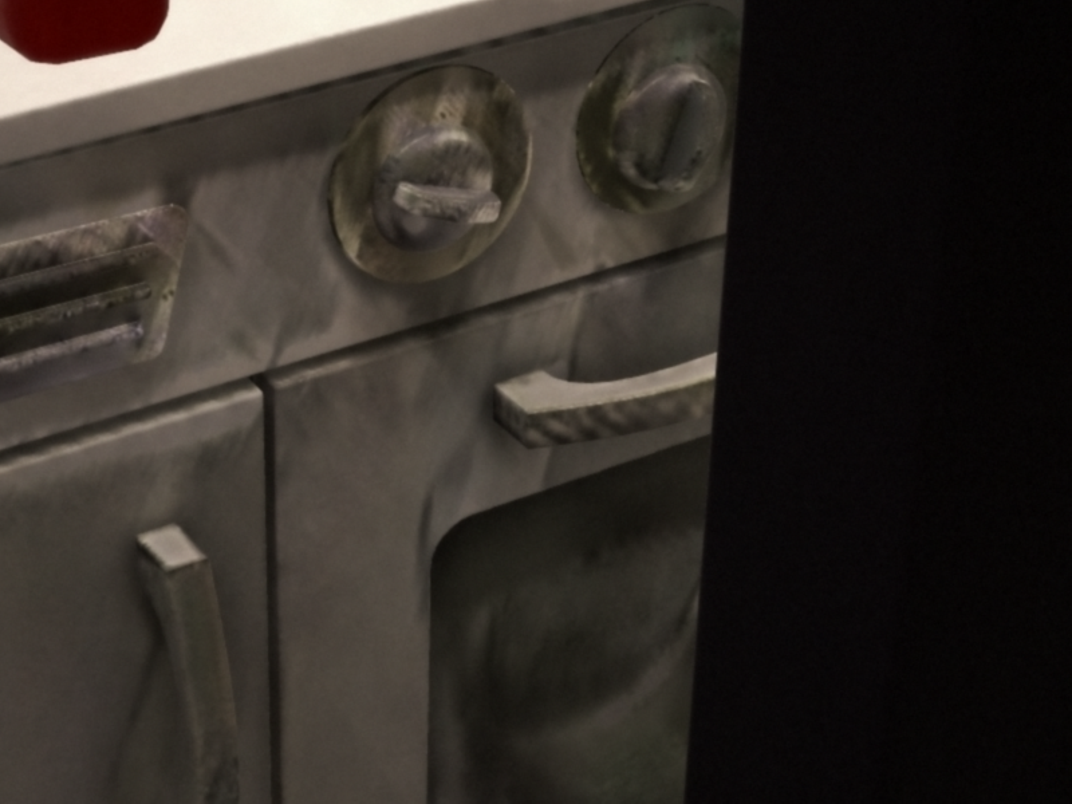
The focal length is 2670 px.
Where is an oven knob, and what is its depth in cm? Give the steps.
Pixel: (458, 176)
Endpoints: (373, 218), (490, 157)
Size in pixels = √((490 - 373)² + (218 - 157)²) = 132 px
Physical size ≈ 3.4 cm
Depth = focal length × physical size / size in pixels = 2670 × 3.4 / 132 = 68.8 cm
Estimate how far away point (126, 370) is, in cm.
64.1
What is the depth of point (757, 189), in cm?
38.6
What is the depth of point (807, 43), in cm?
36.7
